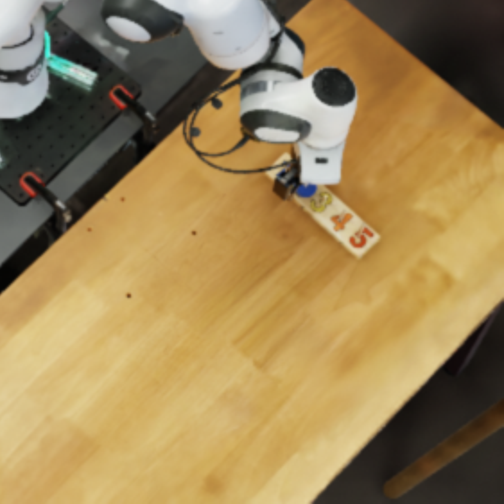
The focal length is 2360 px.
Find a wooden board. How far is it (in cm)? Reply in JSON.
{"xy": [325, 210], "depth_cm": 393.6}
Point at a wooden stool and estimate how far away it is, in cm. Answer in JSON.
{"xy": [408, 479], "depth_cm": 446.9}
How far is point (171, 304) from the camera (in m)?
3.869
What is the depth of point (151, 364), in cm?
382.4
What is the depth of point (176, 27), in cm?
337.3
